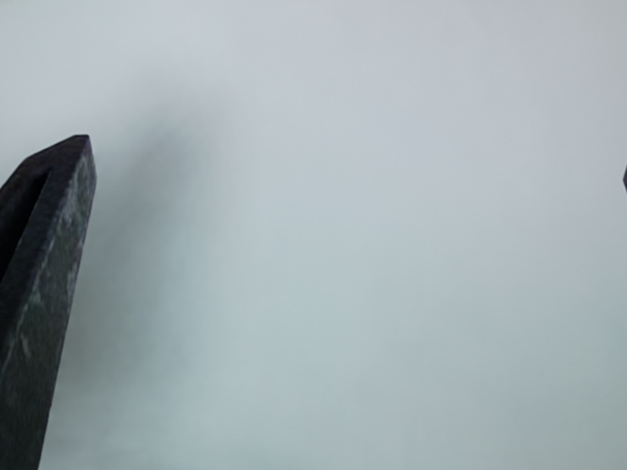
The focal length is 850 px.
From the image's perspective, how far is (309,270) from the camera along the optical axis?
0.229 meters

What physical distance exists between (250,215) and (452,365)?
0.068 metres

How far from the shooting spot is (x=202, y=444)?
20.7 cm

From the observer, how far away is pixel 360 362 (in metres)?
0.226

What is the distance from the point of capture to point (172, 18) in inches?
9.39

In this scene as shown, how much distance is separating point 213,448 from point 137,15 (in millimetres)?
119

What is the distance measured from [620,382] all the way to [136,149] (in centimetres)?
15.1

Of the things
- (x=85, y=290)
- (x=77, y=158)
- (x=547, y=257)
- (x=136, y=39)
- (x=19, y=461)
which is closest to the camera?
(x=19, y=461)

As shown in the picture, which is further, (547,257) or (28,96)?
(547,257)

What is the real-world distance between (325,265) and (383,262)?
0.055 ft

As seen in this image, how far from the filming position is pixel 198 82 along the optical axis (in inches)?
9.26

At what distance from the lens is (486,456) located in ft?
0.753

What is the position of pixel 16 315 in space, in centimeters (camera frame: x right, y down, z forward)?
(-3.1, 0.8, 8.8)

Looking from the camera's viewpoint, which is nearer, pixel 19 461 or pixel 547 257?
pixel 19 461

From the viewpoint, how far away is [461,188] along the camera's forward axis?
9.90 inches

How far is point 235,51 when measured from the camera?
9.51 inches

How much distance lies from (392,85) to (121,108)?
81 mm

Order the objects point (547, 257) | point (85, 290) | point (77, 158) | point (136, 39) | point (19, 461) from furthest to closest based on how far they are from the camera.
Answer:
point (547, 257) > point (136, 39) > point (85, 290) > point (77, 158) > point (19, 461)

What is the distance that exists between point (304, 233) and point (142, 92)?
5.8 centimetres

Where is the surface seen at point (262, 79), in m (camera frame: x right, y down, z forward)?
(-0.015, -0.044, 0.242)

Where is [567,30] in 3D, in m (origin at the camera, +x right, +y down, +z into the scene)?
(0.082, -0.066, 0.281)

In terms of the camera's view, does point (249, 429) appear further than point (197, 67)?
No

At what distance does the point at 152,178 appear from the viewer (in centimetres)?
22.3
